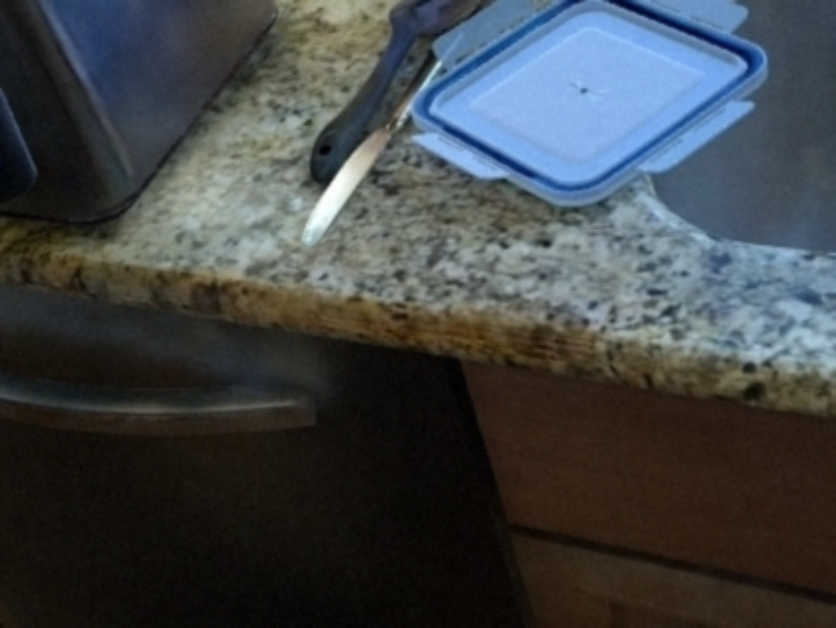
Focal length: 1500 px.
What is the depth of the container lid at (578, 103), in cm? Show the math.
Actual span: about 21.4 cm
Endpoints: (410, 103), (753, 103)
Apparent span = 753 - 410 = 343 px
Distance from the camera = focal length * actual span / apparent span = 1500 * 21.4 / 343 = 93.6 cm
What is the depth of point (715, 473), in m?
0.83
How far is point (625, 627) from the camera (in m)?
1.00
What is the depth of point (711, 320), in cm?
76.3
